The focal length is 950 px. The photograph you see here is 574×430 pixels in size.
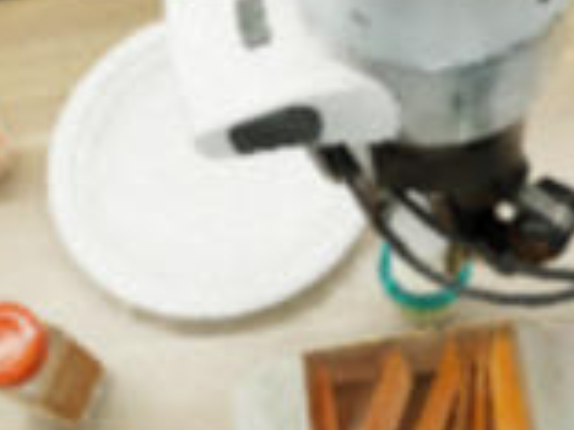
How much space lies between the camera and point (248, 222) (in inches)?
23.93

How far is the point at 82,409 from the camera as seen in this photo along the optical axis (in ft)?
1.832

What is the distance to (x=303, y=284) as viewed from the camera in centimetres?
56.7

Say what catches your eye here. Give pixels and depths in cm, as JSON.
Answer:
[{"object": "spice bottle", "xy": [53, 384], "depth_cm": 50.8}]

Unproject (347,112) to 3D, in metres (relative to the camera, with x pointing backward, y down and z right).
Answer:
(-0.291, -0.031, 0.018)

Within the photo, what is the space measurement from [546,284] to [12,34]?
0.411 m

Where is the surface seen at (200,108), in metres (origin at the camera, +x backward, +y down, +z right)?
(-0.297, -0.033, -0.027)

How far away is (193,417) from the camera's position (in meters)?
0.564

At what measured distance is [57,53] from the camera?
68.0 cm

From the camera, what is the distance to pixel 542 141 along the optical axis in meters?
0.607

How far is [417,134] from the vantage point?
301 millimetres

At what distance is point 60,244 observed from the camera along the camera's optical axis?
2.033ft
